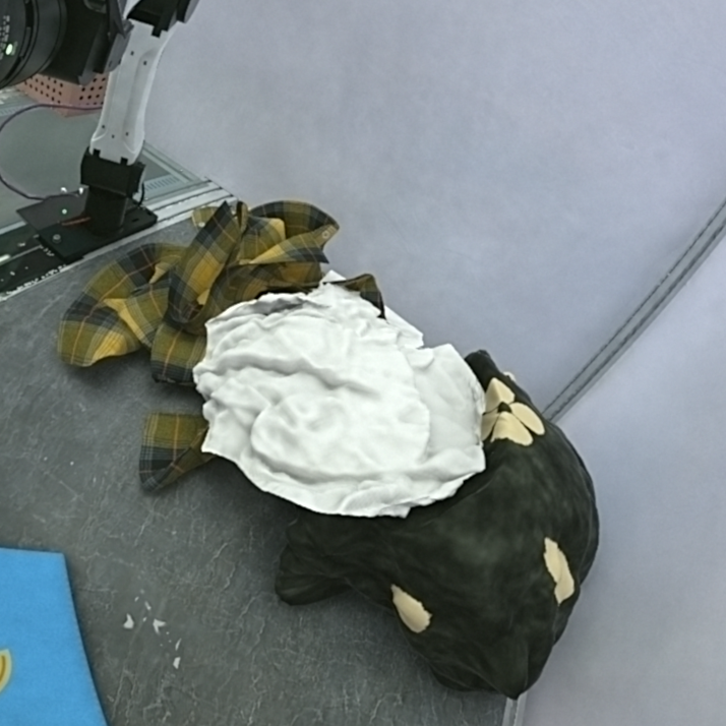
The depth of the white crumpled cloth at (x=350, y=374) is 19 inches.
The distance between the lens and pixel (x=299, y=601) is 16 inches.
Measured point to point, pixel (x=66, y=707) and the white crumpled cloth at (x=350, y=374) are 15 inches apart.
